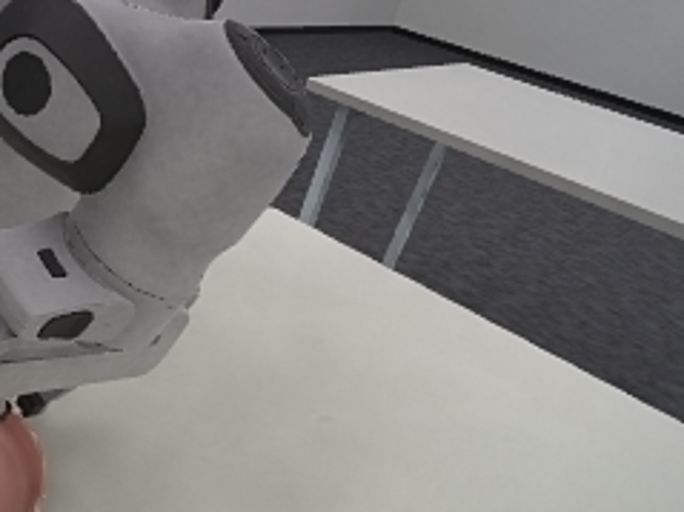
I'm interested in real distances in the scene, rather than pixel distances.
As the crow flies, pixel x=502, y=155 to pixel x=253, y=484 is 1.156 m.
Comparing pixel x=467, y=390 with pixel x=502, y=155, the object at greater depth is pixel x=502, y=155.
The image puts pixel x=253, y=484 at a depth of 0.545 m.
Of pixel x=110, y=296 and pixel x=52, y=393, nearest the camera position is pixel x=110, y=296.
A string stretched from pixel x=52, y=393 to pixel x=467, y=390 would measure 0.402 m.
Of pixel x=393, y=453 and pixel x=238, y=301, the one with the larger depth is pixel x=238, y=301.
The distance of pixel x=238, y=301 from pixel x=110, y=296 is about 0.376 m.
